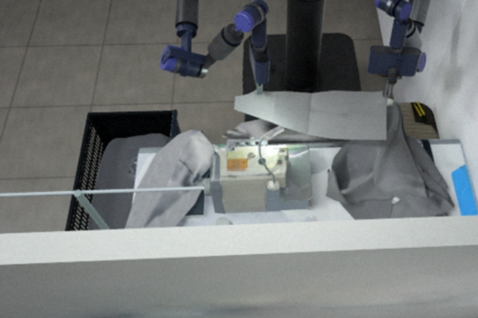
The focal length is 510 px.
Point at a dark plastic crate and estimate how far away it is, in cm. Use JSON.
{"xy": [148, 121], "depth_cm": 226.1}
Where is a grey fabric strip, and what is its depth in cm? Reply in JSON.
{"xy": [363, 123], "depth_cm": 178.2}
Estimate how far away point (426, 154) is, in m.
1.888
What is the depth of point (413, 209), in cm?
175.4
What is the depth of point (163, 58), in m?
1.680
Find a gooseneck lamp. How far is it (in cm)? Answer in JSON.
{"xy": [273, 183], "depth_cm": 156.9}
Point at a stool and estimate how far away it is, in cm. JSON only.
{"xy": [429, 117], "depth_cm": 220.9}
